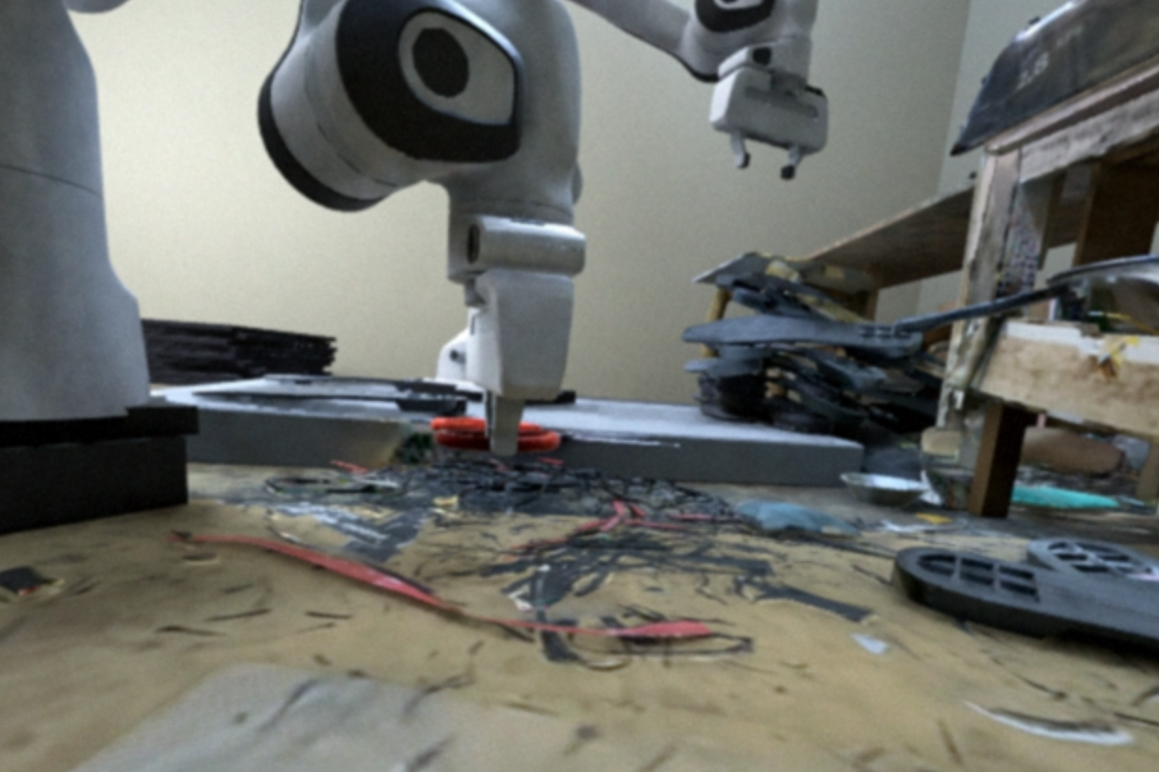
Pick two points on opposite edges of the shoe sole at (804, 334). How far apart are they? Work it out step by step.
Actual size ≈ 29.6 cm
Endpoints: (690, 326), (919, 343)
Size in pixels = √((919 − 690)² + (343 − 326)²) = 230 px
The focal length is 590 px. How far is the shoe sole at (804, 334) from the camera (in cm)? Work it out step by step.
Distance from the camera = focal length × actual size ÷ size in pixels = 590 × 29.6 ÷ 230 = 75.9 cm
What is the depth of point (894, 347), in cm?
72.8
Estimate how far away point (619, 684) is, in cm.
22.5
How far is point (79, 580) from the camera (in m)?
0.283
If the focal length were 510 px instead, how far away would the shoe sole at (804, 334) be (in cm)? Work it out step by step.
Distance from the camera = focal length × actual size ÷ size in pixels = 510 × 29.6 ÷ 230 = 65.6 cm
